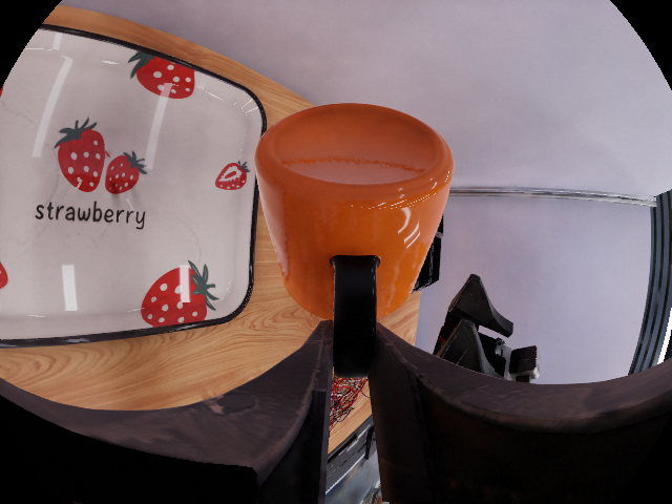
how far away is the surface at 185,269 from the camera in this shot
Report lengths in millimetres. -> 224
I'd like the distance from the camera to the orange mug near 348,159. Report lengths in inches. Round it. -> 3
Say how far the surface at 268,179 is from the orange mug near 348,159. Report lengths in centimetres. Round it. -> 3
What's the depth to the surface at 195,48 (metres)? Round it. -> 0.19
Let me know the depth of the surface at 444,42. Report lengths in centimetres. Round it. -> 20
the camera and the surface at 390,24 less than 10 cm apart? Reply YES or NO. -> NO
